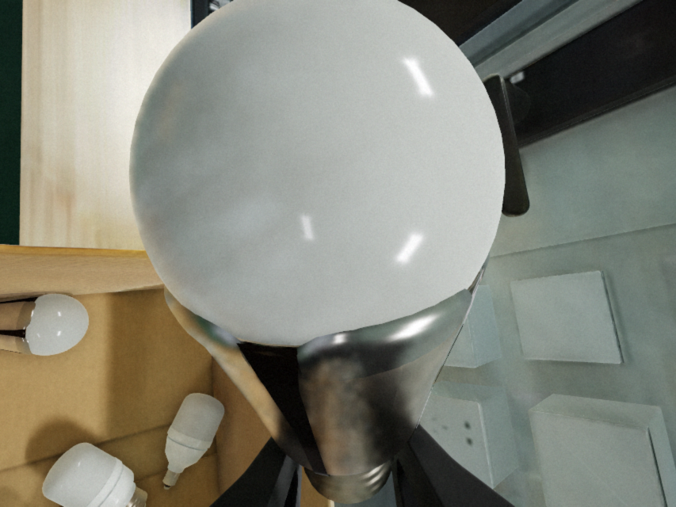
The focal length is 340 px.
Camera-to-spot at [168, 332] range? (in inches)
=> About 16.2 in
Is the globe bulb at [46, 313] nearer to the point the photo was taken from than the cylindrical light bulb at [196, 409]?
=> Yes
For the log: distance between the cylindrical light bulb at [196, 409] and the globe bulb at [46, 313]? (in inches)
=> About 6.9 in
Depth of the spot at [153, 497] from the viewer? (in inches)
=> About 14.7 in
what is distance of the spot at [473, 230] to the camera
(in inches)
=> About 1.6 in
